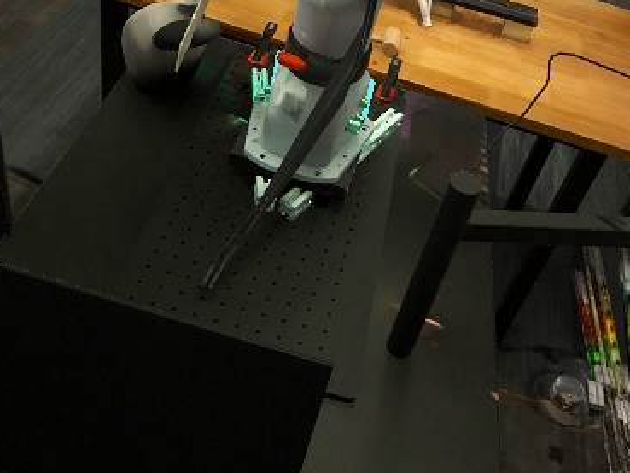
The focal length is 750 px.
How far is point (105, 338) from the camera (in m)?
0.62
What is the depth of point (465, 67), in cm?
150.8
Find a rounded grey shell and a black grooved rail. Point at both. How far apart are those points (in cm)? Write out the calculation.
Rounded grey shell: at (175, 35), depth ~ 107.0 cm
Black grooved rail: at (516, 29), depth ~ 161.3 cm
Offset in the image plane ~ 61.0 cm
Depth offset = 161.3 - 107.0 = 54.3 cm
Distance = sqrt(offset in the image plane**2 + depth offset**2) = sqrt(61.0**2 + 54.3**2) = 81.7 cm
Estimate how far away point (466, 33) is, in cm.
161.1
